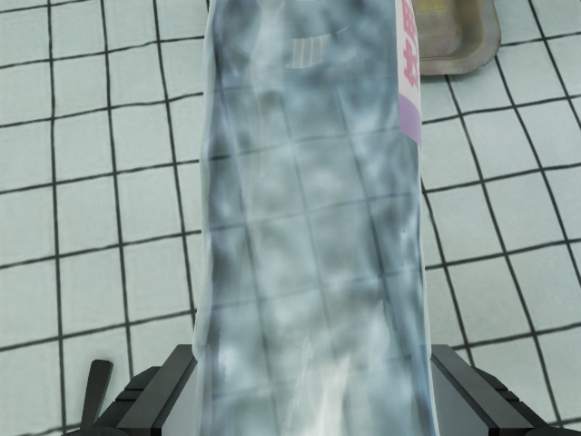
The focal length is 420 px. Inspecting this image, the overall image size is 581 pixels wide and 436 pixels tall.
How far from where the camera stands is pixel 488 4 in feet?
0.94

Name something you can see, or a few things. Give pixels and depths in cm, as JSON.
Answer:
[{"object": "spoon", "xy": [104, 369], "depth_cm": 23.0}]

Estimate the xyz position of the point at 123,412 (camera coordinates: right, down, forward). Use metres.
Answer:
(-0.028, 0.033, 0.072)

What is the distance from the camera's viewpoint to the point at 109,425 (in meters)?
0.07

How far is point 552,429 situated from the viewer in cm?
5.9

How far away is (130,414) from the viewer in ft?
0.21

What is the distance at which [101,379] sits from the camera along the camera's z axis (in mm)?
228

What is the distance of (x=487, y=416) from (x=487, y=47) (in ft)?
0.90

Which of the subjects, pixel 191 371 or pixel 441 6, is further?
pixel 441 6

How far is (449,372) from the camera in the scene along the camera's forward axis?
0.260 ft

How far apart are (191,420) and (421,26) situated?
11.61 inches

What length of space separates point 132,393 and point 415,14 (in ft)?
0.99

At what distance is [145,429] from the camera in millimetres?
61

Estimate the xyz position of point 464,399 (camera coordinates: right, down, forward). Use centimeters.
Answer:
(2.8, 2.9, 6.9)

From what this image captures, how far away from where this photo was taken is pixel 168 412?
65 millimetres

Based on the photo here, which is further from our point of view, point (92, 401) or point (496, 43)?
point (496, 43)

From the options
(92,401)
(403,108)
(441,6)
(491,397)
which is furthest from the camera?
(441,6)
